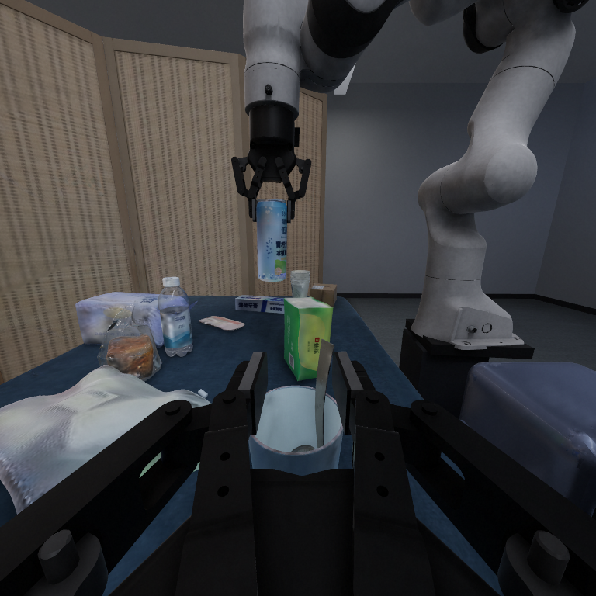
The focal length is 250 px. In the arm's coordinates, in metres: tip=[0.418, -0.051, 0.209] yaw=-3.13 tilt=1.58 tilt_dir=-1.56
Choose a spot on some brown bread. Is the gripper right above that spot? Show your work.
Brown bread: at (122, 341)
Where the gripper would land: (298, 593)
Offset right in the image ≈ -0.304 m
Offset up in the image ≈ 0.276 m
Image right, in the arm's axes = (cos(yaw), sin(yaw)) = (cos(-3.13), sin(-3.13)) = (-1.000, -0.012)
Image up, in the arm's axes = (-sin(yaw), cos(yaw)) = (0.012, -1.000)
Move = offset right × image right + offset up × image up = -0.304 × (-1.000, -0.012) + 0.276 × (0.012, -1.000) = (0.307, -0.272) m
Target = tip + move = (0.418, -0.051) + (0.307, -0.272) = (0.725, -0.323) m
Length of the move = √(0.307² + (-0.272)²) = 0.410 m
Lined up (within 0.02 m)? 0.410 ≥ 0.02, so no
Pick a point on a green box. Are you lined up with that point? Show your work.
Green box: at (299, 345)
Where the gripper would land: (298, 593)
Offset right in the image ≈ 0.002 m
Offset up in the image ≈ 0.263 m
Image right, in the arm's axes = (cos(yaw), sin(yaw)) = (cos(-3.13), sin(-3.13)) = (-1.000, -0.012)
Image up, in the arm's axes = (-sin(yaw), cos(yaw)) = (0.012, -1.000)
Move = offset right × image right + offset up × image up = 0.002 × (-1.000, -0.012) + 0.263 × (0.012, -1.000) = (0.001, -0.263) m
Target = tip + move = (0.418, -0.051) + (0.001, -0.263) = (0.419, -0.314) m
Length of the move = √(0.001² + (-0.263)²) = 0.263 m
Lined up (within 0.02 m)? 0.263 ≥ 0.02, so no
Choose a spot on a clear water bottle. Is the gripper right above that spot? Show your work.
Clear water bottle: at (179, 334)
Where the gripper would land: (298, 593)
Offset right in the image ≈ -0.241 m
Offset up in the image ≈ 0.350 m
Image right, in the arm's axes = (cos(yaw), sin(yaw)) = (cos(-3.13), sin(-3.13)) = (-1.000, -0.012)
Image up, in the arm's axes = (-sin(yaw), cos(yaw)) = (0.012, -1.000)
Move = offset right × image right + offset up × image up = -0.241 × (-1.000, -0.012) + 0.350 × (0.012, -1.000) = (0.245, -0.347) m
Target = tip + move = (0.418, -0.051) + (0.245, -0.347) = (0.663, -0.398) m
Length of the move = √(0.245² + (-0.347)²) = 0.425 m
Lined up (within 0.02 m)? 0.425 ≥ 0.02, so no
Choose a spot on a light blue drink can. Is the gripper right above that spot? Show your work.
Light blue drink can: at (277, 223)
Where the gripper would land: (298, 593)
Offset right in the image ≈ -0.037 m
Offset up in the image ≈ 0.329 m
Image right, in the arm's axes = (cos(yaw), sin(yaw)) = (cos(-3.13), sin(-3.13)) = (-1.000, -0.012)
Image up, in the arm's axes = (-sin(yaw), cos(yaw)) = (0.012, -1.000)
Move = offset right × image right + offset up × image up = -0.037 × (-1.000, -0.012) + 0.329 × (0.012, -1.000) = (0.041, -0.329) m
Target = tip + move = (0.418, -0.051) + (0.041, -0.329) = (0.459, -0.380) m
Length of the move = √(0.041² + (-0.329)²) = 0.332 m
Lined up (within 0.02 m)? 0.332 ≥ 0.02, so no
